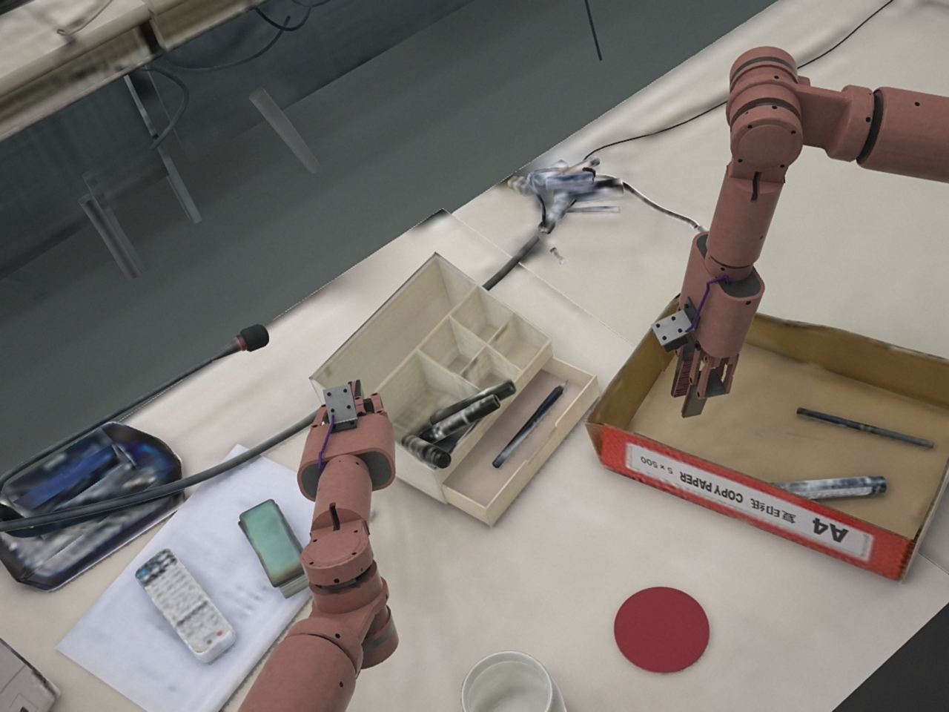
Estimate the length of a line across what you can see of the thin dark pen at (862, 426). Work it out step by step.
True size ≈ 14.0 cm
Edges: (797, 410), (933, 445)
Size in pixels = √((933 − 797)² + (445 − 410)²) = 140 px
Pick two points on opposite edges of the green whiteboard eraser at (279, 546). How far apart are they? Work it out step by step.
True size ≈ 4.6 cm
Edges: (258, 559), (297, 537)
Size in pixels = √((297 − 258)² + (559 − 537)²) = 45 px
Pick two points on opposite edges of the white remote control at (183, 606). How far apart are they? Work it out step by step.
True size ≈ 4.6 cm
Edges: (167, 619), (204, 591)
Size in pixels = √((204 − 167)² + (619 − 591)²) = 46 px
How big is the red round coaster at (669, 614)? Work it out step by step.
True size ≈ 9.1 cm
Edges: (613, 630), (710, 630)
Size in pixels = 710 − 613 = 97 px
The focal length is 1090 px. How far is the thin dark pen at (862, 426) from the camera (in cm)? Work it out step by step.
Distance = focal length × true size ÷ size in pixels = 1090 × 14.0 ÷ 140 = 109.0 cm
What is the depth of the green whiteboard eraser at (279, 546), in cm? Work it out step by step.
Distance = focal length × true size ÷ size in pixels = 1090 × 4.6 ÷ 45 = 111.4 cm
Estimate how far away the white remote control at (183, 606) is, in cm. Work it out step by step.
Distance = focal length × true size ÷ size in pixels = 1090 × 4.6 ÷ 46 = 109.0 cm
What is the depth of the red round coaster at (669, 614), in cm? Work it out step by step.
Distance = focal length × true size ÷ size in pixels = 1090 × 9.1 ÷ 97 = 102.3 cm
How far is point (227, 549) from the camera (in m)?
1.199
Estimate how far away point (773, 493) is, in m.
1.061
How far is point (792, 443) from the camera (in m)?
1.166
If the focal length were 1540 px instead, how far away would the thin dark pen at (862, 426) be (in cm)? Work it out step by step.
Distance = focal length × true size ÷ size in pixels = 1540 × 14.0 ÷ 140 = 154.0 cm
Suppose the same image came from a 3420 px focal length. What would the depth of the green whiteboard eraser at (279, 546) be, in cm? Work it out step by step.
Distance = focal length × true size ÷ size in pixels = 3420 × 4.6 ÷ 45 = 349.6 cm
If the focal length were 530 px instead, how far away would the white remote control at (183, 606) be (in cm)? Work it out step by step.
Distance = focal length × true size ÷ size in pixels = 530 × 4.6 ÷ 46 = 53.0 cm
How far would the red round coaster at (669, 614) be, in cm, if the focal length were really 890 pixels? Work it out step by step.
Distance = focal length × true size ÷ size in pixels = 890 × 9.1 ÷ 97 = 83.5 cm
